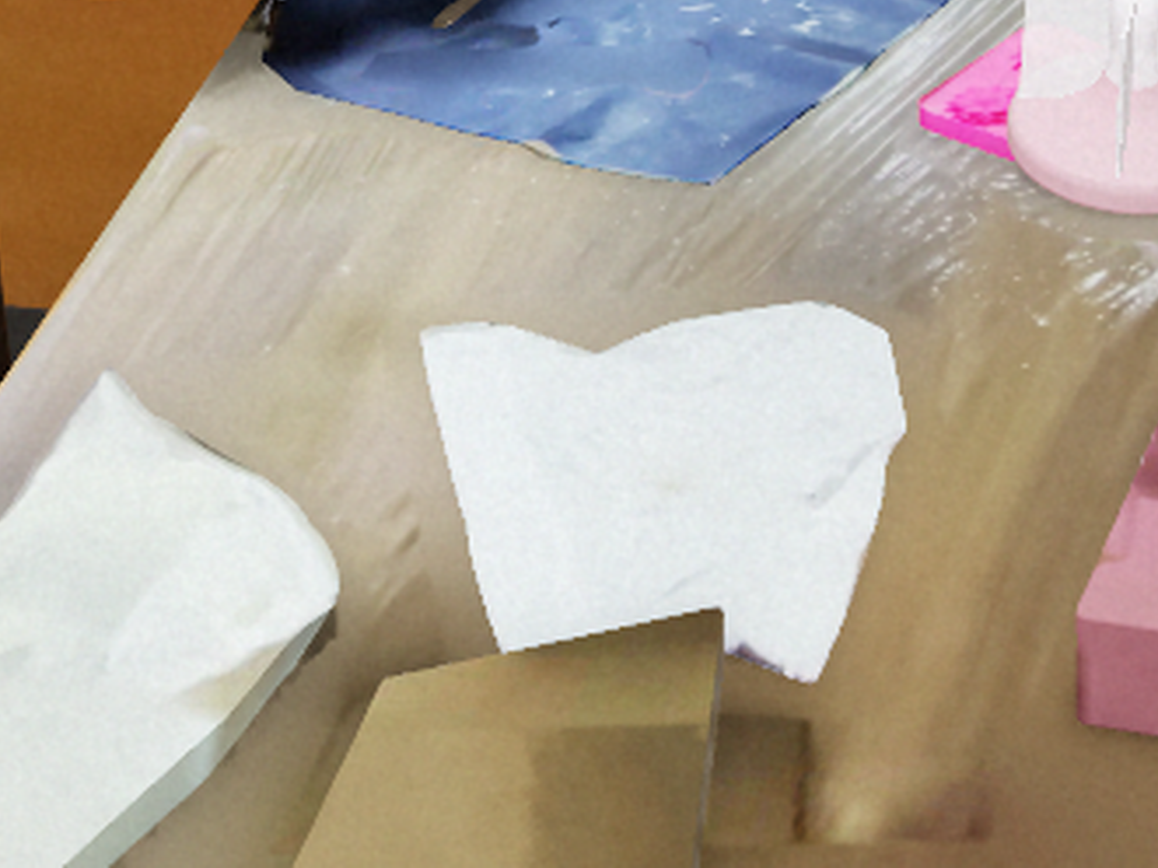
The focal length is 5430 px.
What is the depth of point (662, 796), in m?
1.74
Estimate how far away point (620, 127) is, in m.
2.13
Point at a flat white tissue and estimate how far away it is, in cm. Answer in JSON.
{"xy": [725, 411], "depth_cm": 195.1}
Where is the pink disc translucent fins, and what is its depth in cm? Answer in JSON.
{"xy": [1100, 103], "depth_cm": 205.9}
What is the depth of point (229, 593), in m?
1.84
